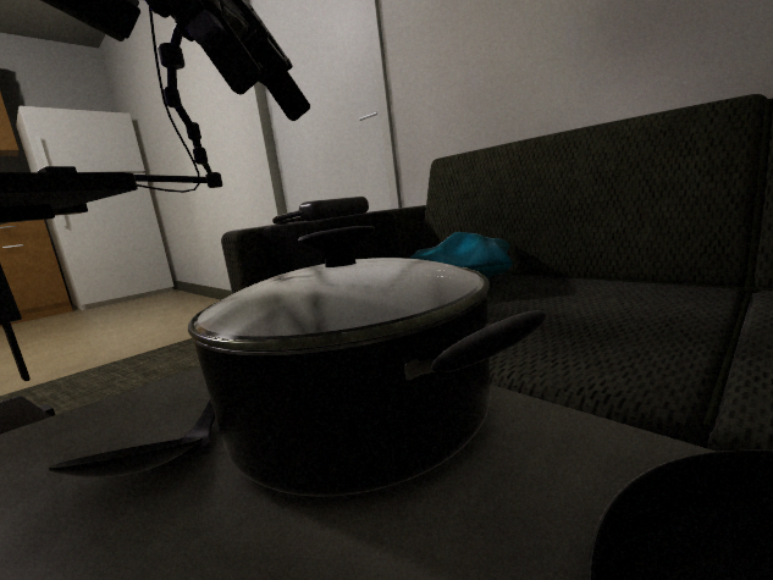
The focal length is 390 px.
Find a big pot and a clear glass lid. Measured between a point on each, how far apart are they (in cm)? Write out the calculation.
Big pot: at (359, 407), depth ≈ 21.9 cm
Clear glass lid: at (292, 322), depth ≈ 22.1 cm
Gap in the image plane ≈ 6.1 cm
Depth gap = 22.1 − 21.9 = 0.2 cm
Straight-line distance = √(gap in the image plane² + depth gap²) = √(6.1² + 0.2²) = 6.1 cm
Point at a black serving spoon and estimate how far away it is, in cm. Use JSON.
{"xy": [170, 448], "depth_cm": 27.3}
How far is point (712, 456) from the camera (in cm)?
19.4
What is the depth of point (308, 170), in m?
2.063
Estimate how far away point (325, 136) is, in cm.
189.9
